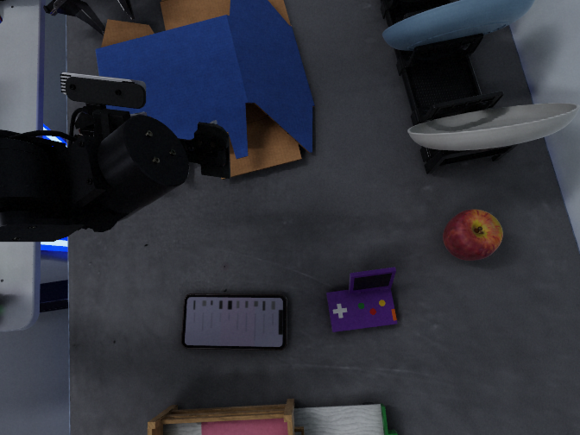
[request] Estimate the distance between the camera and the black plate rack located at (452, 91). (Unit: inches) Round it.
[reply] 24 in
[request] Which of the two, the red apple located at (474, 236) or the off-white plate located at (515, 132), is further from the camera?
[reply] the red apple
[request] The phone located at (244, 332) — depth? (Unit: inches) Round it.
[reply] 22 in
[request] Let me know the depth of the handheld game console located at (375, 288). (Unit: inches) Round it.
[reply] 21 in
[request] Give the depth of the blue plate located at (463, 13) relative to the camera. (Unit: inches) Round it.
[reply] 18 in
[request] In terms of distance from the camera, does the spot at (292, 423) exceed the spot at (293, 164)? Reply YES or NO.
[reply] NO
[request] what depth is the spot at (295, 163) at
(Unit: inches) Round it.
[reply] 24 in
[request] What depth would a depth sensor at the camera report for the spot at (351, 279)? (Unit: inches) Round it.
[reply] 20 in
